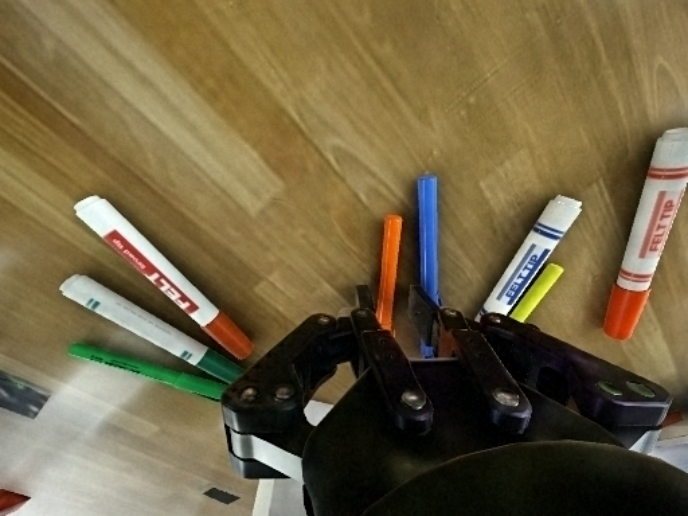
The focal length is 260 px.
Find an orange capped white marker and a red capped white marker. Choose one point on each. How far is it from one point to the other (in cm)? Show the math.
Orange capped white marker: at (647, 225), depth ≈ 14.6 cm
Red capped white marker: at (129, 246), depth ≈ 14.4 cm
Gap in the image plane ≈ 28.9 cm
Depth gap = 14.6 − 14.4 = 0.2 cm
Total distance = √(gap in the image plane² + depth gap²) = √(28.9² + 0.2²) = 28.9 cm
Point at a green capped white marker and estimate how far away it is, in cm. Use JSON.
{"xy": [118, 311], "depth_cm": 16.6}
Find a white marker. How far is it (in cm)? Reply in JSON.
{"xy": [527, 268], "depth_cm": 15.5}
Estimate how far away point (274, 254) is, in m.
0.163
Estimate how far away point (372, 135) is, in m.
0.133
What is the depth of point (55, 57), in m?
0.115
